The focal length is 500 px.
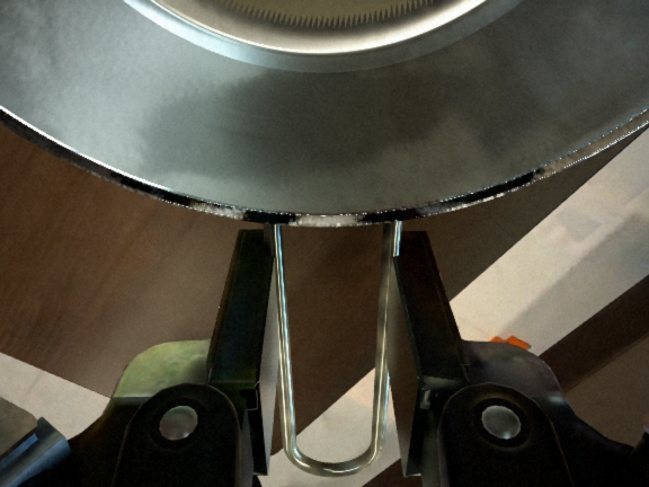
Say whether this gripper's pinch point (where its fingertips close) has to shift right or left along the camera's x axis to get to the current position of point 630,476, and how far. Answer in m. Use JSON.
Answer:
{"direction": "right", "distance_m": 0.030}

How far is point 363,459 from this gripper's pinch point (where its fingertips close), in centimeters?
4.6

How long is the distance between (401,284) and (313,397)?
0.904 feet

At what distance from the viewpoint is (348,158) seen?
8.1 cm

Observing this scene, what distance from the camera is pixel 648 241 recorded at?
113.9 cm

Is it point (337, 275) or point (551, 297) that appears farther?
point (551, 297)

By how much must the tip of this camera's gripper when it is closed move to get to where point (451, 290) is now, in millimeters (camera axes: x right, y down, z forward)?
(71, 21, 192)

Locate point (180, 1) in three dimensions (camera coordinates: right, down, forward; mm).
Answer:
(-23, -39, 81)

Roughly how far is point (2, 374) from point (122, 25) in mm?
1512

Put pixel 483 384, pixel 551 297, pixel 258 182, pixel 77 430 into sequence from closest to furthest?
pixel 483 384 → pixel 258 182 → pixel 551 297 → pixel 77 430

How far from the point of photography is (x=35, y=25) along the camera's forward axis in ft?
0.235

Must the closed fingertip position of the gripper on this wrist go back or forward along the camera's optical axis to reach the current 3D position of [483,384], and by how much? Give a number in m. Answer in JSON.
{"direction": "back", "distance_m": 0.040}

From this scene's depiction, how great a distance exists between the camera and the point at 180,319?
295 mm

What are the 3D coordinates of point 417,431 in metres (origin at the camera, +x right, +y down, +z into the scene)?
(0.012, 0.025, 0.067)

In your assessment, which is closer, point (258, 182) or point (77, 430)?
point (258, 182)

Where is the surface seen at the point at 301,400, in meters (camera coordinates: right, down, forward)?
(-0.016, 0.105, 0.337)

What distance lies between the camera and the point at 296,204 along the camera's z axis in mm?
78

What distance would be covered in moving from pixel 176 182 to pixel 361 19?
0.040 meters

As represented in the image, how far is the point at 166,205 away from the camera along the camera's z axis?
0.832ft

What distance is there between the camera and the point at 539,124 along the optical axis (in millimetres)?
75

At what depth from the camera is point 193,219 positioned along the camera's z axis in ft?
0.848

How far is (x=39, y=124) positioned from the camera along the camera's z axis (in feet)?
0.231

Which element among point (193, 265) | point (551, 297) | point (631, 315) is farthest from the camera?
point (551, 297)

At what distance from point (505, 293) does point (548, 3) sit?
1.209m

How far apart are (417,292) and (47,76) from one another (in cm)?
6.2

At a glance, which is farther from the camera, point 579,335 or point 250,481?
point 579,335
